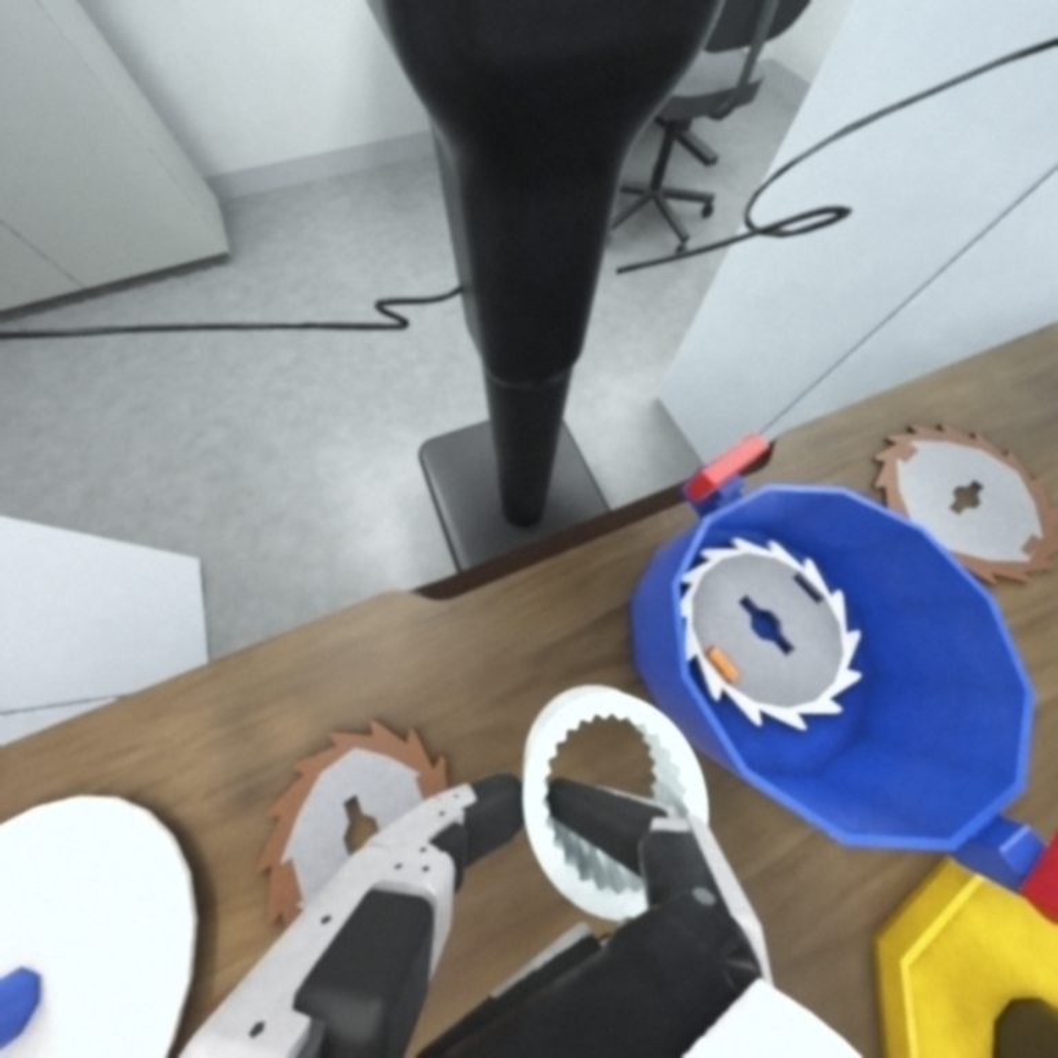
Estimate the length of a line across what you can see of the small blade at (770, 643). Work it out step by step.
Real span ≈ 12.4 cm
Endpoints: (767, 541), (773, 716)
Span in the image = √((773 − 767)² + (716 − 541)²) = 175 px
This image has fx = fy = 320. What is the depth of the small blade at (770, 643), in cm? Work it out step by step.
Distance = focal length × real span ÷ span in the image = 320 × 12.4 ÷ 175 = 22.7 cm
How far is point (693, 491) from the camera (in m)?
0.19
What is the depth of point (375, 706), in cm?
23.5
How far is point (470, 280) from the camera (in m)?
0.28
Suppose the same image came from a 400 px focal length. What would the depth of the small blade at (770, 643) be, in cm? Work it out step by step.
Distance = focal length × real span ÷ span in the image = 400 × 12.4 ÷ 175 = 28.3 cm
